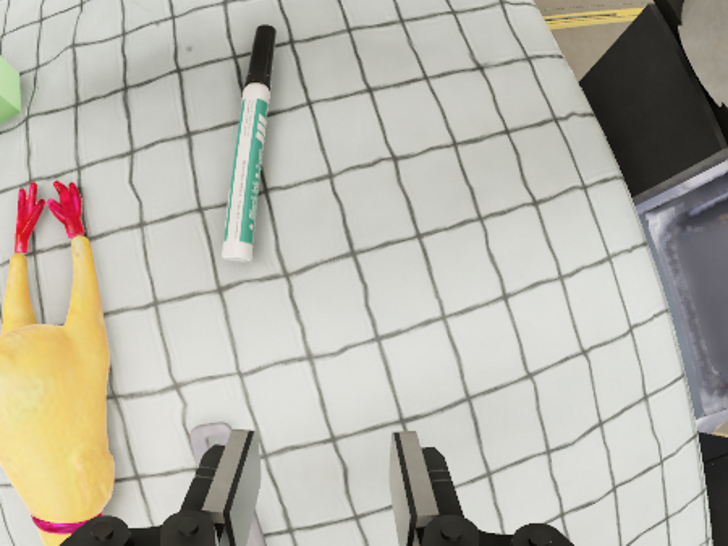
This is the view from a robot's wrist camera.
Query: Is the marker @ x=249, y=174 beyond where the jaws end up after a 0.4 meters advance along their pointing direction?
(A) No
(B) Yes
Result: (A) No
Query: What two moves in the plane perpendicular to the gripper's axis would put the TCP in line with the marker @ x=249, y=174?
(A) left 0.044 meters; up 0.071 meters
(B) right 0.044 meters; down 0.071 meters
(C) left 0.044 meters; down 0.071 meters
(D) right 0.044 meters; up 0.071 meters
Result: (A) left 0.044 meters; up 0.071 meters
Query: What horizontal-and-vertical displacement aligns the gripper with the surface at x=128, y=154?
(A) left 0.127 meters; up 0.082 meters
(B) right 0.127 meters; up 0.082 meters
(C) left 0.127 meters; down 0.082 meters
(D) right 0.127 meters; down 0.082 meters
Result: (A) left 0.127 meters; up 0.082 meters
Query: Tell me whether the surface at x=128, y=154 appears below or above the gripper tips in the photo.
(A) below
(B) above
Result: (B) above
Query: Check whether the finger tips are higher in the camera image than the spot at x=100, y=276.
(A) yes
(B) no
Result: (B) no
